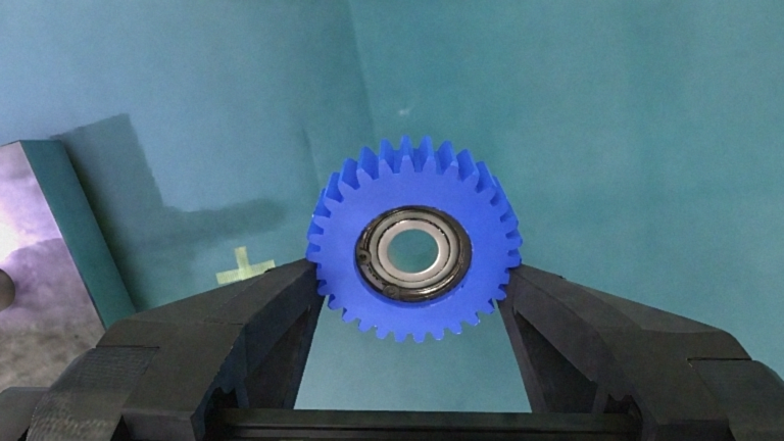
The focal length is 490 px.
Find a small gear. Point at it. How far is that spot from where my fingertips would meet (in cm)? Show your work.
Where the fingertips would meet: pixel (410, 274), depth: about 16.4 cm
Small gear: pixel (356, 232), depth: about 14.0 cm
Ahead = object depth - fingertip depth = 14.0 - 16.4 = -2.4 cm
Right of the fingertips: about -1.6 cm
Down from the fingertips: about -1.5 cm
Total distance = sqrt(ahead^2 + right^2 + down^2) = sqrt((-2.4)^2 + (-1.6)^2 + (-1.5)^2) = 3.3 cm
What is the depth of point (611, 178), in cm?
22.3
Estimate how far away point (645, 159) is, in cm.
22.2
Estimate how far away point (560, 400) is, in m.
0.12
